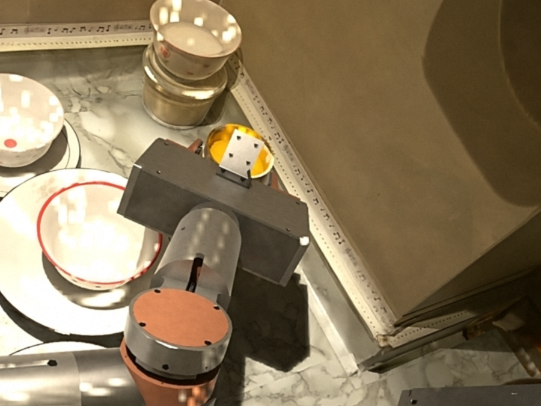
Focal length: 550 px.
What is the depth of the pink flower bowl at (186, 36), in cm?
63.3
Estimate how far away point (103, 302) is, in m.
0.554
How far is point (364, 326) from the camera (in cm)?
58.3
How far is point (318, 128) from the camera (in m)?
0.612
